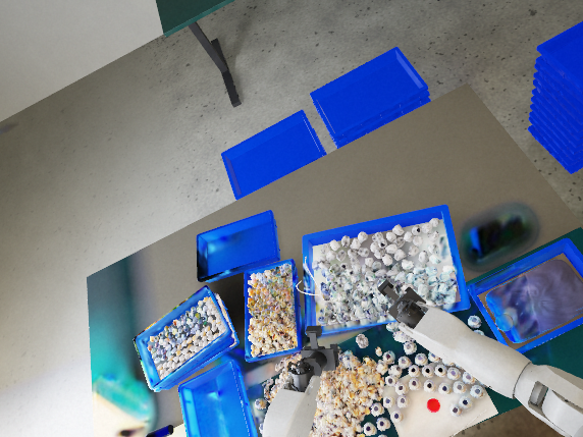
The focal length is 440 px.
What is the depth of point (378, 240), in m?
1.60
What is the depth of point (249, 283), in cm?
168.6
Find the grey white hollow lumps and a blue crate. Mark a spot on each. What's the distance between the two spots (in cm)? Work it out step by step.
Grey white hollow lumps: at (406, 274), depth ≈ 153.0 cm
Blue crate: at (167, 319), depth ≈ 166.6 cm
Gap across the image ≈ 91.6 cm
Depth gap = 166.6 − 153.0 = 13.6 cm
Straight-line distance = √(gap across the image² + depth gap²) = √(91.6² + 13.6²) = 92.6 cm
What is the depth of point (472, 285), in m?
1.44
